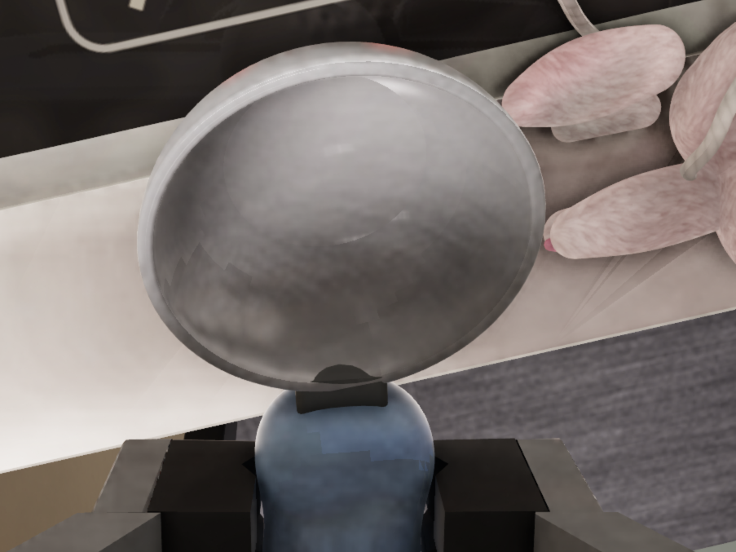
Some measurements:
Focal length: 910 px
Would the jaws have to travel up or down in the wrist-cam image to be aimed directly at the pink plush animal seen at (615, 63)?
up

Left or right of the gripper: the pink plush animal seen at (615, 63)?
right

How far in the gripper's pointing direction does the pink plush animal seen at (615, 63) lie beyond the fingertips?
0.028 metres

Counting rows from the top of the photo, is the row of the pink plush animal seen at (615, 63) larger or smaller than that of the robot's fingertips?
smaller

